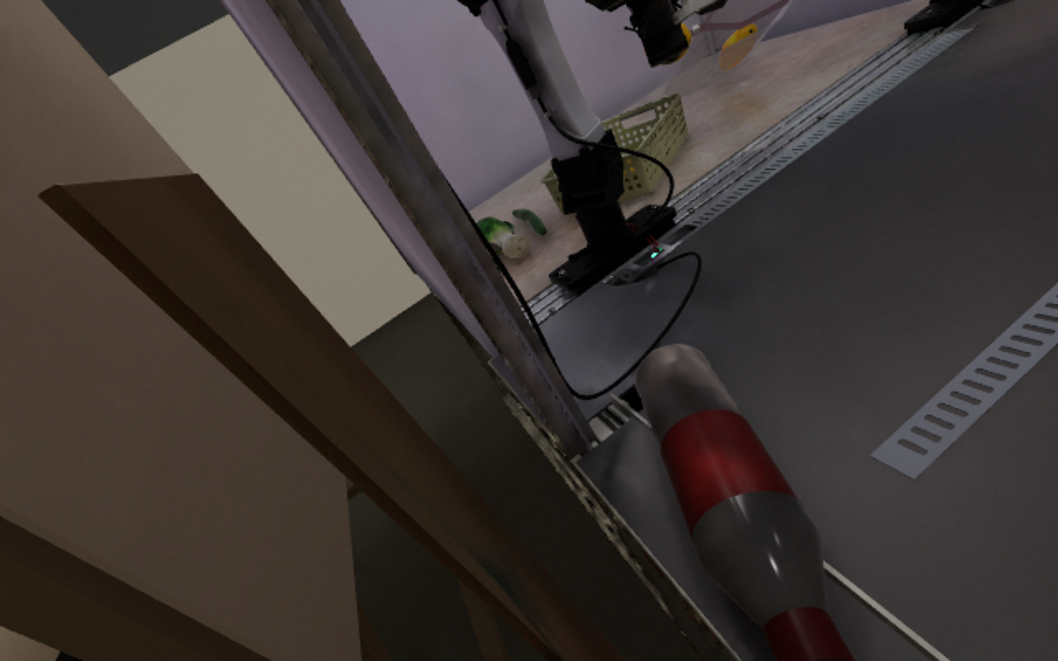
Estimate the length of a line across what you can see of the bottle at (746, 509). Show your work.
Physical size ≈ 6.2 cm
Opposite edges: (692, 543), (788, 483)
Apparent size = sqrt((788 - 692)^2 + (543 - 483)^2) = 113 px
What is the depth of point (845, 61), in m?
0.850
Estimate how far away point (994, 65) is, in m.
0.584
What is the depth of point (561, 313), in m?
0.603
